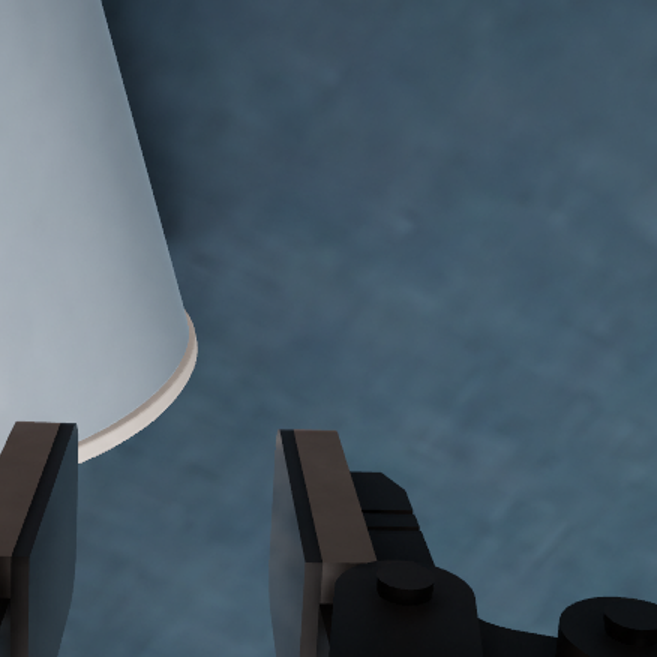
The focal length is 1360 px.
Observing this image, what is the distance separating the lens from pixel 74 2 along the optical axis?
0.227 m

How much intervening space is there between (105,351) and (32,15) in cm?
6.1

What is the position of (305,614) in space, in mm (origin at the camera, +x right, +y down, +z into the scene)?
(-2, 26, 125)

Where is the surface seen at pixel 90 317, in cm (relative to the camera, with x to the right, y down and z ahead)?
(-4.2, -0.2, 23.9)

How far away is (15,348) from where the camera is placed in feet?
0.761

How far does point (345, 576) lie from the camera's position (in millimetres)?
120

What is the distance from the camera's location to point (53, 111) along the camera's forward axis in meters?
0.225

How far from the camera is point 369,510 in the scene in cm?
14.6

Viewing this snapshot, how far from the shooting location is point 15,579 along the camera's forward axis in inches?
4.81

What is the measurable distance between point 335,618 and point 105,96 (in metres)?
0.146

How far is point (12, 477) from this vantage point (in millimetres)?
138

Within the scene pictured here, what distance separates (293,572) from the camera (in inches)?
5.31

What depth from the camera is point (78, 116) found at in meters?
0.230

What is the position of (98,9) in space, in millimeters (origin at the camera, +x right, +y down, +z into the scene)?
(-41, -56, 237)
